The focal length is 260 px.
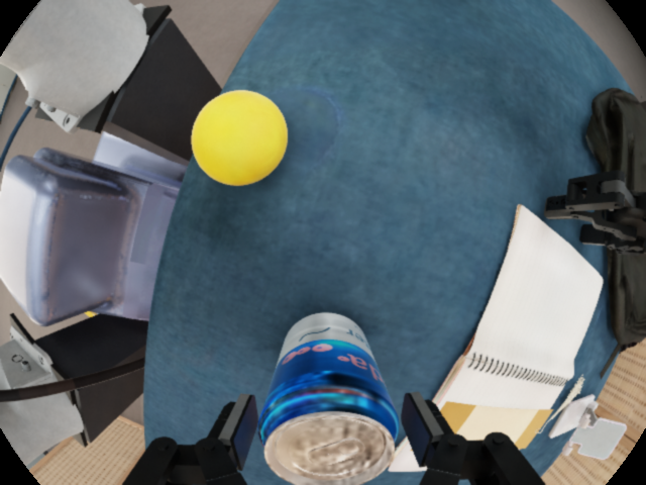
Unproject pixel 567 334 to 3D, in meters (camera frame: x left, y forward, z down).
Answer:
(-0.293, 0.192, 0.110)

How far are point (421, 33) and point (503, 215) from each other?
0.628 feet

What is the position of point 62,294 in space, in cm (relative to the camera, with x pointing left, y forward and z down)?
(34.4, 20.7, 6.9)

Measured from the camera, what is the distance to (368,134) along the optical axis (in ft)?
0.607

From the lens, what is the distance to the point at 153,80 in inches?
8.43

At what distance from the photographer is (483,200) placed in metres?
0.188

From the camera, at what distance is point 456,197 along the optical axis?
0.188 meters

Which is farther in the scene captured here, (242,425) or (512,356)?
(512,356)

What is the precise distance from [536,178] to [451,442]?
0.246m

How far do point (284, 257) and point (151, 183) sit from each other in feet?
1.024

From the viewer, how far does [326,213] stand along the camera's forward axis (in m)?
0.188

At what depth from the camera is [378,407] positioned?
8.6 cm

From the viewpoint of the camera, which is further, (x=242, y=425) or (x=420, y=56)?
(x=420, y=56)

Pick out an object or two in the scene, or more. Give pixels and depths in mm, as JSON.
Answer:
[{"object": "yellow ball", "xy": [229, 156], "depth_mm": 130}, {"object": "open notebook", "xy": [532, 363], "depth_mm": 184}]

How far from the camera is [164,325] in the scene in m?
0.191

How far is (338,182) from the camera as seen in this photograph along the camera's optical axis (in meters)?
0.187

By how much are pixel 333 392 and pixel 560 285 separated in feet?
0.888
